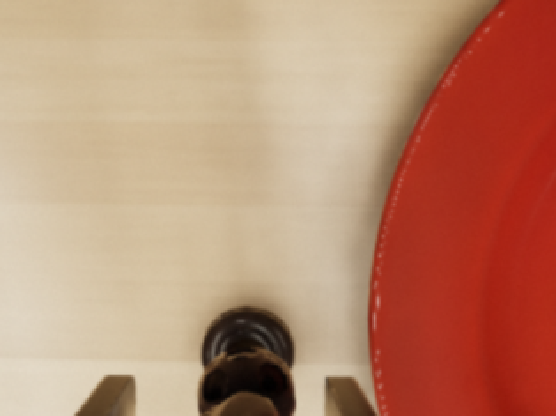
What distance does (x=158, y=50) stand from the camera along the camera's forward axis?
0.20 m

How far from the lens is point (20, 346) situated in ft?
0.68

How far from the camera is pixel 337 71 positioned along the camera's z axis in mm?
206

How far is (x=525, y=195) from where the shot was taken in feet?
0.67

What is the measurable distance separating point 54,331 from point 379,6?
0.15 metres

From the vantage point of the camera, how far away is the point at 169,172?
20.6cm

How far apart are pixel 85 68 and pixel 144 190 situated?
1.68 inches

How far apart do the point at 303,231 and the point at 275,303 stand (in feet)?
0.09

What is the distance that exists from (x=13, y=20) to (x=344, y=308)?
5.55 inches

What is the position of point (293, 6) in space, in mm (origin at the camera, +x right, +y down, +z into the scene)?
(4, -62, 205)

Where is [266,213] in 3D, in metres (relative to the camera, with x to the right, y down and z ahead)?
(-0.004, 0.002, 0.207)

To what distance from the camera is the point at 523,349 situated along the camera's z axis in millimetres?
208

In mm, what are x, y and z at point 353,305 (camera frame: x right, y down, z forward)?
(25, 33, 209)

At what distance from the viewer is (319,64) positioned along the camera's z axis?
206 mm

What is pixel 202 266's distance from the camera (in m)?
0.21

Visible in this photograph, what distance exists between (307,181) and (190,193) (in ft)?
0.12

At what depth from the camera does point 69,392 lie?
0.683 ft
